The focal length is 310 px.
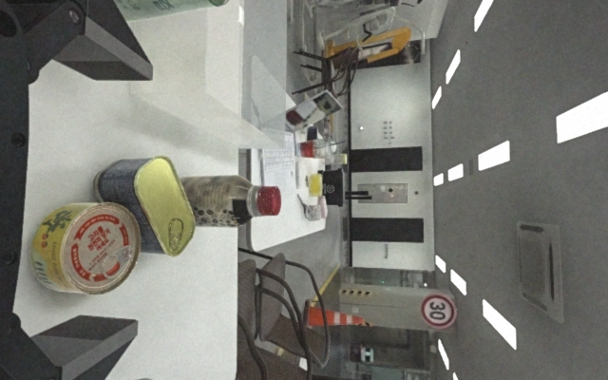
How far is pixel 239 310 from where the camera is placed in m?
1.439

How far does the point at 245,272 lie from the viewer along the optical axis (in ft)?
4.887

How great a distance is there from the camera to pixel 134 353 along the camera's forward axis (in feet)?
1.070

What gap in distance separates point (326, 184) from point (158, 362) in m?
1.579

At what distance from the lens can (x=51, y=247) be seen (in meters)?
0.224

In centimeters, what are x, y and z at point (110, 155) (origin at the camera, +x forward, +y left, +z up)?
(30.0, 18.8, 3.4)

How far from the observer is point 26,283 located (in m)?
0.227

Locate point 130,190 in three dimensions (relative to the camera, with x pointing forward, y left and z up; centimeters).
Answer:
(27.0, 15.1, 0.0)

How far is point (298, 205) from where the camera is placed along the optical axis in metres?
1.408

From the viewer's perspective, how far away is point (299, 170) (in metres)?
1.353

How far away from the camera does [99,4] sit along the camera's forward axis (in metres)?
0.102

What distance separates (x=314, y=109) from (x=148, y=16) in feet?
2.753

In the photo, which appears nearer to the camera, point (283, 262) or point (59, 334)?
point (59, 334)

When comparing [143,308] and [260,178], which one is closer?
[143,308]

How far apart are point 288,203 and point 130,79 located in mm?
1123

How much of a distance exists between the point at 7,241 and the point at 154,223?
24.2 cm

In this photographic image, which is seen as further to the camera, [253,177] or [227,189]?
[253,177]
